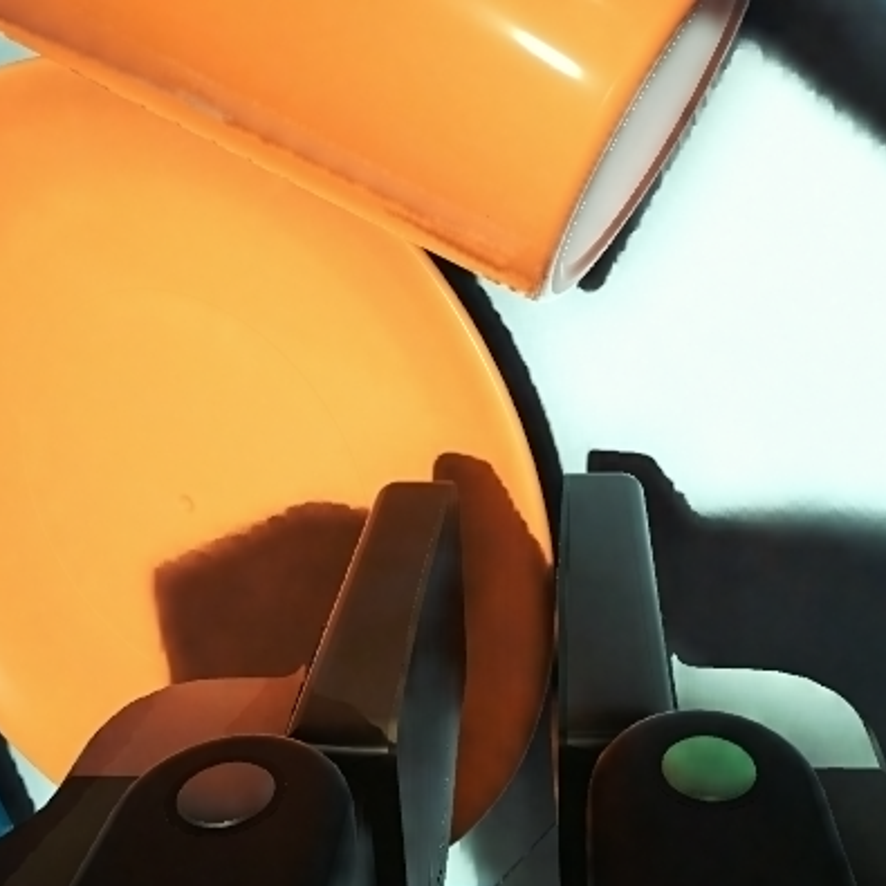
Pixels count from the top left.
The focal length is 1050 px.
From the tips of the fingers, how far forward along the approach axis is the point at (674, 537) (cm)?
Roughly 0.7 centimetres.
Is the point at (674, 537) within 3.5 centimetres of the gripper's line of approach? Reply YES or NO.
YES.
